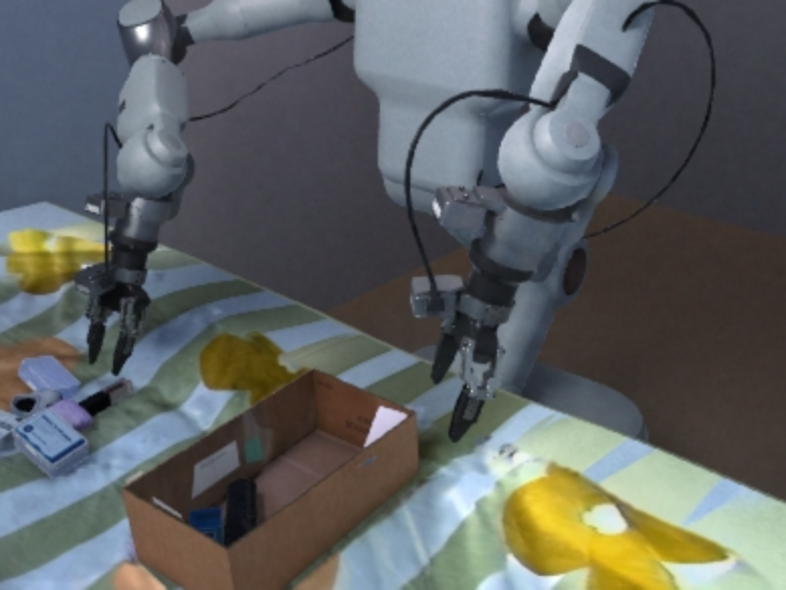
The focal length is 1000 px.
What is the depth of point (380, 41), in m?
1.586
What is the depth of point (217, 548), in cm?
105.2
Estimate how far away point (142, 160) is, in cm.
138.9
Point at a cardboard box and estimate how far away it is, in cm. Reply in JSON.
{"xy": [336, 447], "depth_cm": 135.0}
